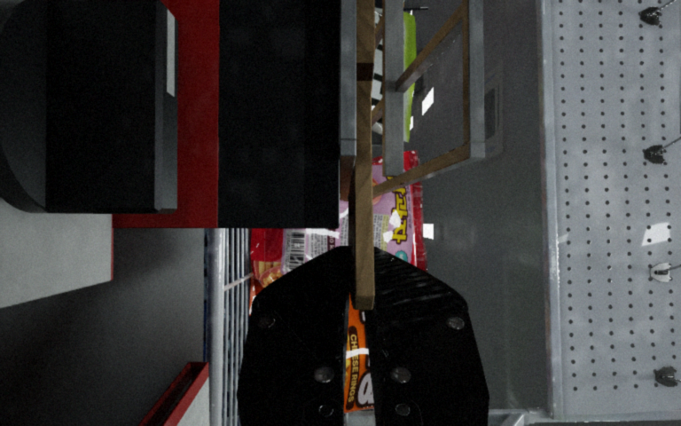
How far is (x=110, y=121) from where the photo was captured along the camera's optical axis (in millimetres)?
88

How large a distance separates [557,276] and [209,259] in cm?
43.4

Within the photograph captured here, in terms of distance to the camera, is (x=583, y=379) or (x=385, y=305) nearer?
(x=385, y=305)

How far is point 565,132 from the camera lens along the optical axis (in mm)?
631

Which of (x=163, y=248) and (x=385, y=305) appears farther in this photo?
(x=163, y=248)

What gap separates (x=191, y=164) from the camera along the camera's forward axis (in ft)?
0.409

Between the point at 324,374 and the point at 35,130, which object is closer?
the point at 35,130

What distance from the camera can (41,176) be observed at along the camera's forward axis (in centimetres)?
8.6

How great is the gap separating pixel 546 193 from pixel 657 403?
0.289 m

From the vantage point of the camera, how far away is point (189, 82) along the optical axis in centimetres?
12.5

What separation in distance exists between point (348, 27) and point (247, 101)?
0.099 feet

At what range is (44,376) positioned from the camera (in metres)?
0.154

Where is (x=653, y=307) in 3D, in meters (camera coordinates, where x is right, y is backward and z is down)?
(0.385, -0.621, 0.116)

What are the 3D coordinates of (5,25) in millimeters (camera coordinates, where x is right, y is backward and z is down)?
(-51, -77, -29)

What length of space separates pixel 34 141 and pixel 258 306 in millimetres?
74

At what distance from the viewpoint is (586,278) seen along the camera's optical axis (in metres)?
0.620

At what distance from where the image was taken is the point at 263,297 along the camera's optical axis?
0.475 ft
